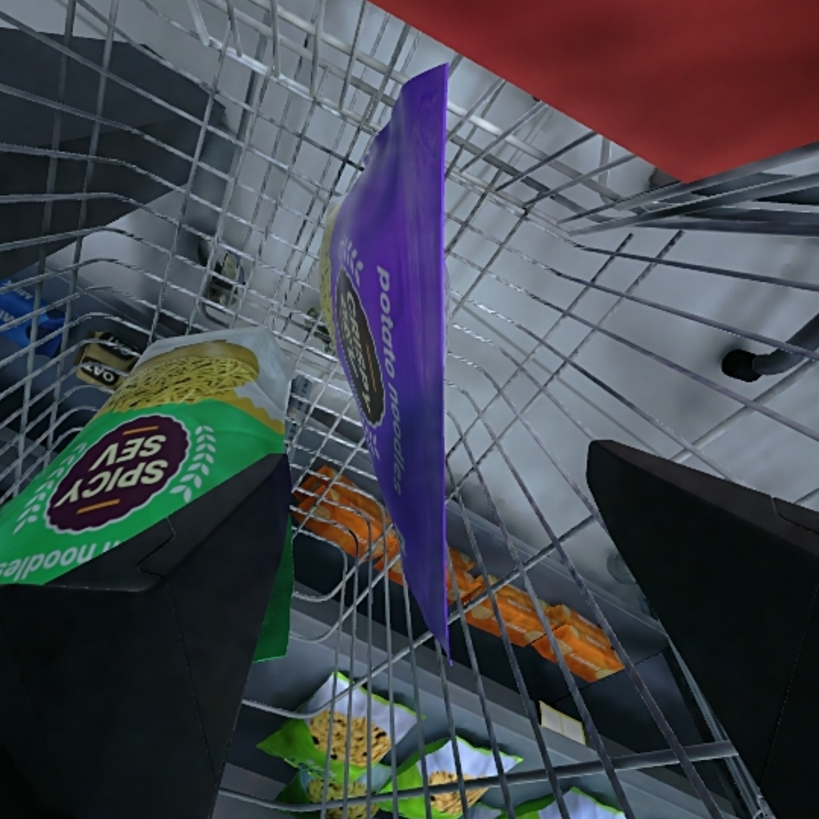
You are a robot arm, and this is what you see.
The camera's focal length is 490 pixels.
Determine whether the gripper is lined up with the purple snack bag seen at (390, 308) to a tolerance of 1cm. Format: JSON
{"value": false}

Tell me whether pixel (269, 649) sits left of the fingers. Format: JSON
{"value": true}

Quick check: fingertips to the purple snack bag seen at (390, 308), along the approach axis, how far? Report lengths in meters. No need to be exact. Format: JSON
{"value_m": 0.07}

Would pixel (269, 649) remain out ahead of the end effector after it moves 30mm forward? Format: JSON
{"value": true}

